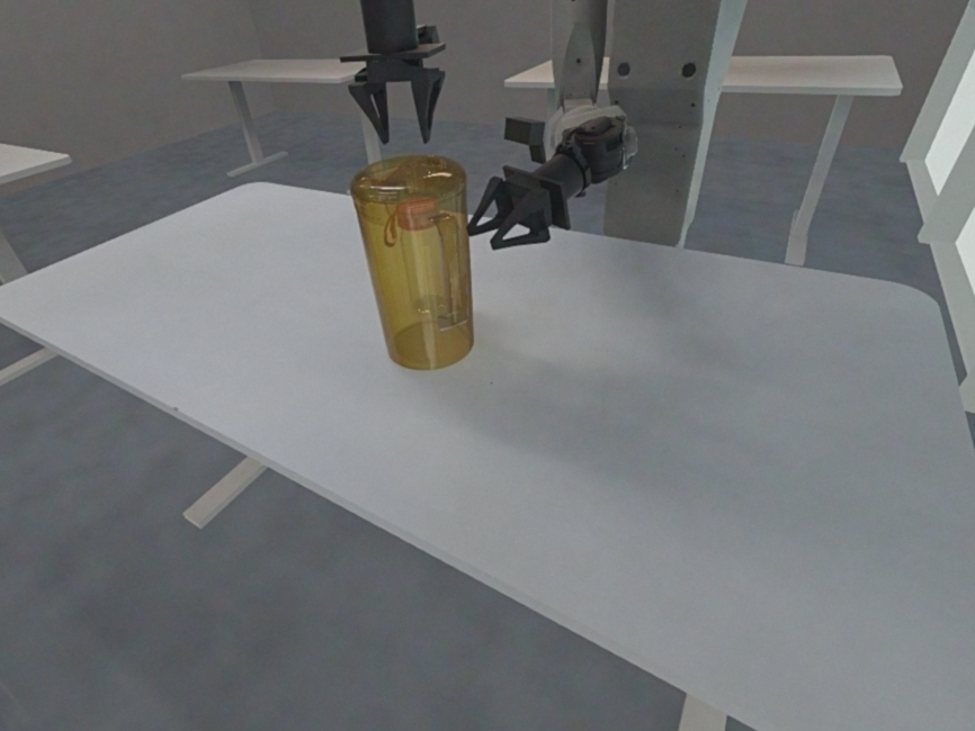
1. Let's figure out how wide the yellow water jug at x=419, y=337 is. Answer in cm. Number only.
13.9
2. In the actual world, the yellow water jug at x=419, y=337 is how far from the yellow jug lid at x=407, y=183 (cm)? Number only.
21.5
